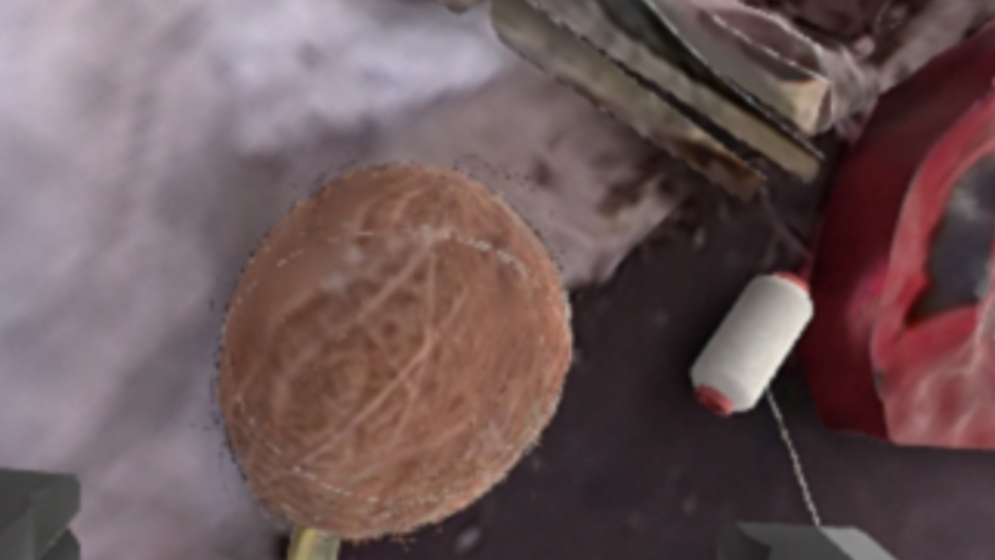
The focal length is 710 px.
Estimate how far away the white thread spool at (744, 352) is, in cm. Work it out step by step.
True size ≈ 5.6 cm
Opposite edges: (708, 408), (796, 275)
Apparent size = √((796 - 708)² + (408 - 275)²) = 159 px
Distance = focal length × true size / apparent size = 710 × 5.6 / 159 = 25.0 cm
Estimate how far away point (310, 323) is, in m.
0.124
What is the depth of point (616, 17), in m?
0.206
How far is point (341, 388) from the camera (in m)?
0.121
